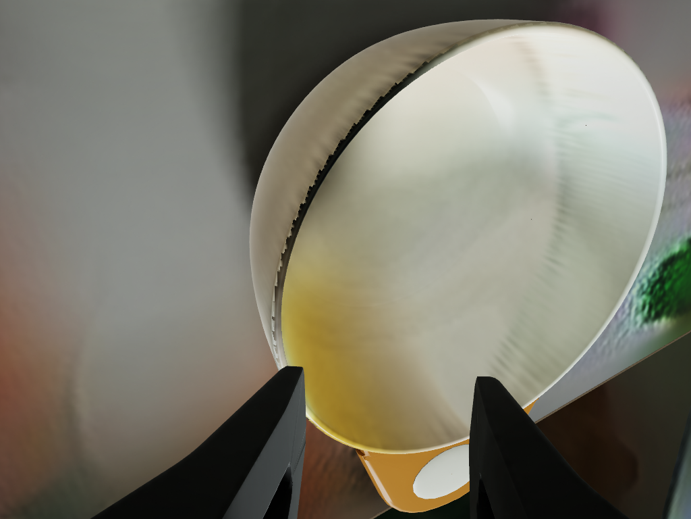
Question: Compute the lateral displacement of the cream bowl at (501, 215) from the center of the fingertips. [cm] Format: JSON Positive means left.
Answer: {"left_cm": -3.0}

Question: Looking at this frame, should the TCP go left to align with point (568, 193)? Format: JSON
Answer: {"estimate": false}

Question: What side-to-side motion aligns the claw with point (470, 399)? [cm] Format: JSON Count left as positive.
Answer: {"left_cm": -2.2}

Question: Find the left/right offset of point (258, 206) relative to the tips of the gripper. [cm] Format: JSON Count left as positive.
Answer: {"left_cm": 3.0}

Question: Measured only along the gripper's pointing direction, how far away from the fingertips is the cream bowl at (501, 215)? [cm] Format: JSON
Answer: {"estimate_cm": 11.5}

